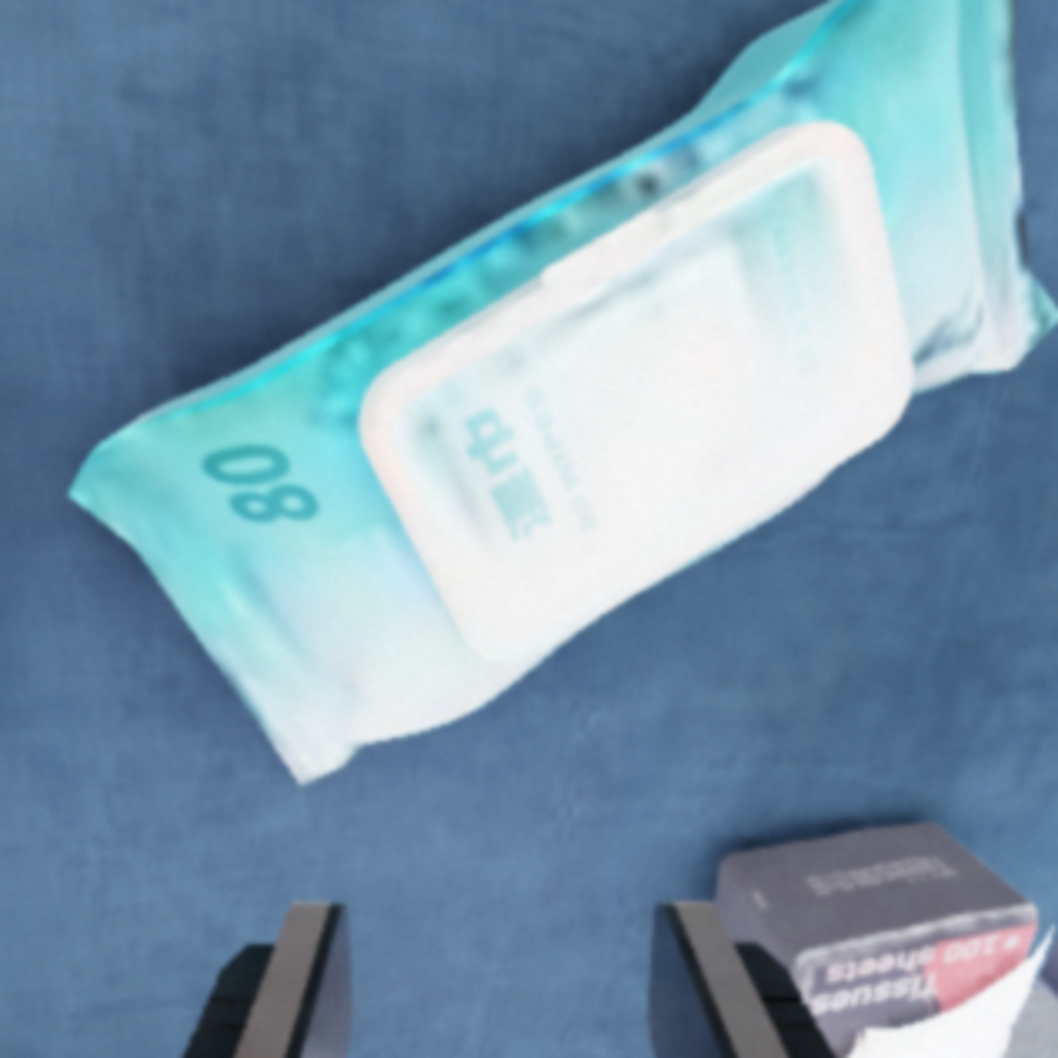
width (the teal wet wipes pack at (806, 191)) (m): 0.08
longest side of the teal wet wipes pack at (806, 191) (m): 0.20
